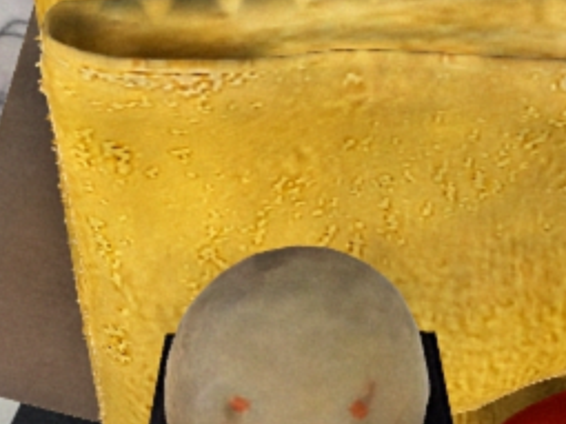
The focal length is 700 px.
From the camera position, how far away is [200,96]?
0.124m

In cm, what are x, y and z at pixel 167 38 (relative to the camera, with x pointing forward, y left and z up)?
(12.5, 2.1, 3.2)

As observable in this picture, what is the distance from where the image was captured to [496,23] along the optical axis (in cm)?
12.7

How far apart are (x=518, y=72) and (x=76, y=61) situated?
8.0 cm

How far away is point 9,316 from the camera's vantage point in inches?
7.82

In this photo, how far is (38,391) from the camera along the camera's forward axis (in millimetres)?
220

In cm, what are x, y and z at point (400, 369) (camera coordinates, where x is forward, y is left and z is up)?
(9.0, -1.5, -1.9)

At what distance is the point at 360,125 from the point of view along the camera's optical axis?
14.0cm

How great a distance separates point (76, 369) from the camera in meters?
0.213

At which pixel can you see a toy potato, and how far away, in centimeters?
(340, 356), 8.6 centimeters

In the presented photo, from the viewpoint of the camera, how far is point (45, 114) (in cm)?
15.6

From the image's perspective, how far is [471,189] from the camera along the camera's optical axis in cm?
14.6
